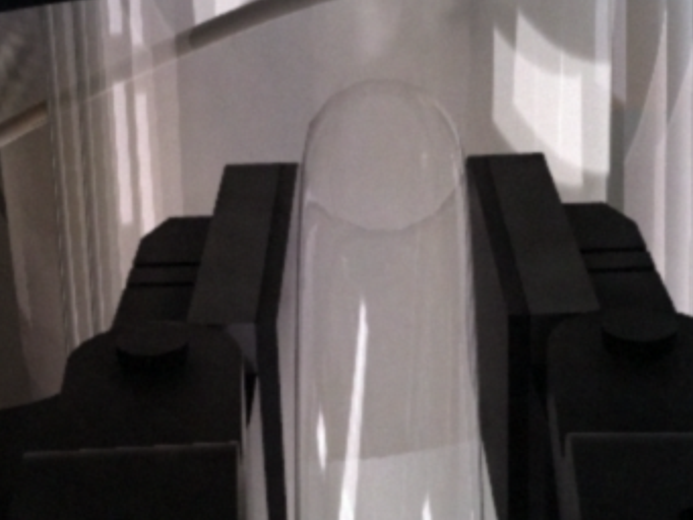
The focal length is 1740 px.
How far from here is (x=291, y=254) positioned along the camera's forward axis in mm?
143

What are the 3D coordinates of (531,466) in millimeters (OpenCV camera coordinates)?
(13, 15, 128)

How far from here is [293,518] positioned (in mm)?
138

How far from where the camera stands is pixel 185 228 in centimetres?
15.3

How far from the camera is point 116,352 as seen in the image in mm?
117

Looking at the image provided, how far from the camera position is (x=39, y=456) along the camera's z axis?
0.315ft

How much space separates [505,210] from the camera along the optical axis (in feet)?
0.470

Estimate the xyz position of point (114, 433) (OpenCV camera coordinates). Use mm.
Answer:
(-14, 11, 108)

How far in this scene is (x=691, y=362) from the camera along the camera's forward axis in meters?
0.115

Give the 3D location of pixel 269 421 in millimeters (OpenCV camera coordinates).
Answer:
(-6, 12, 128)

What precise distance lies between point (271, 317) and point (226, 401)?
15 mm

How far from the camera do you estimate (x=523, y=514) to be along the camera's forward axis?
131mm

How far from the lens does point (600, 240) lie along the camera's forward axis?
0.482ft
